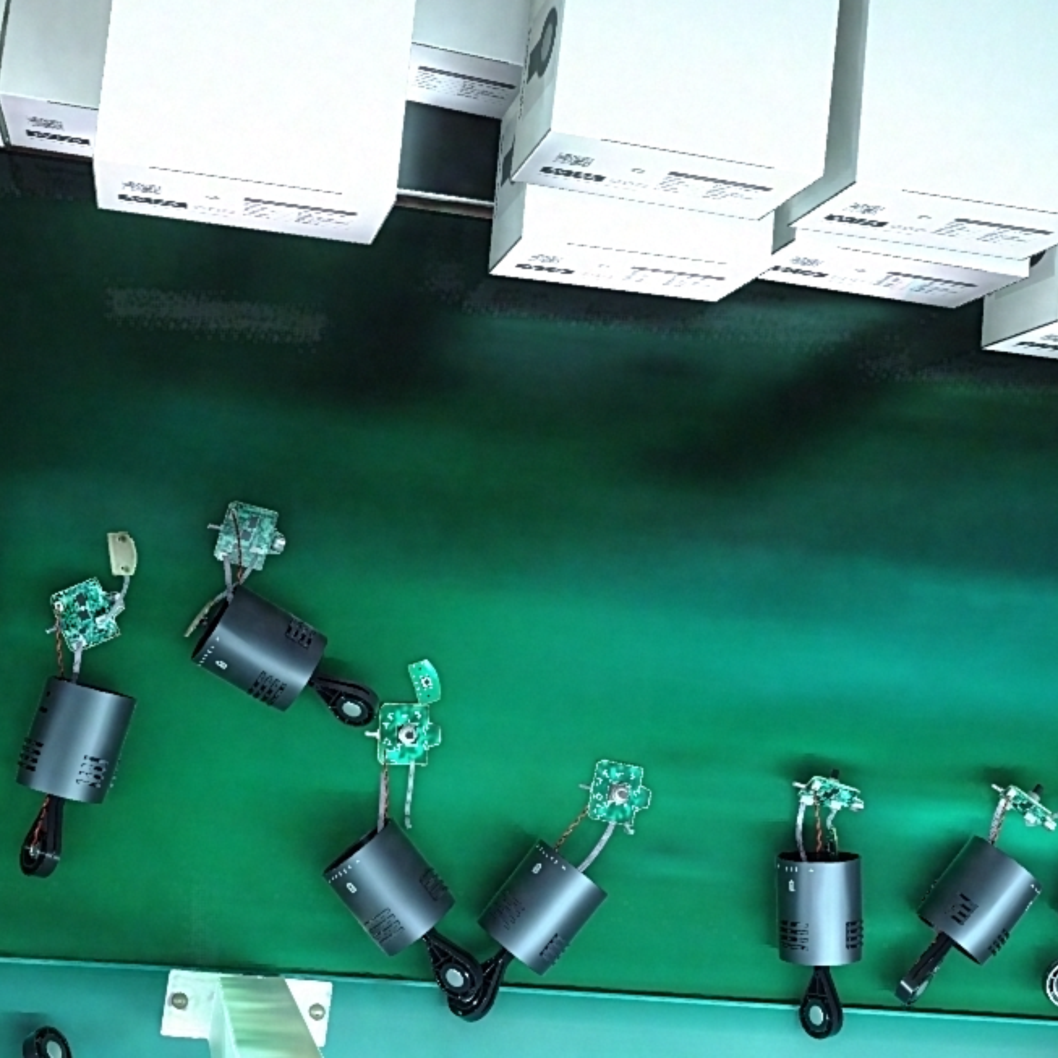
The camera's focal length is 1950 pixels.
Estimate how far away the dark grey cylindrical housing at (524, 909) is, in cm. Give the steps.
Real size ≈ 5.5 cm
Edge pixels: (499, 890), (570, 945)
Size in the image = √((570 - 499)² + (945 - 890)²) = 90 px
Distance = focal length × real size / size in the image = 1950 × 5.5 / 90 = 119.2 cm
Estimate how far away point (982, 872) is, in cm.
126.7
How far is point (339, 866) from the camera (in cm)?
117.6
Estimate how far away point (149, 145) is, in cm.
100.4
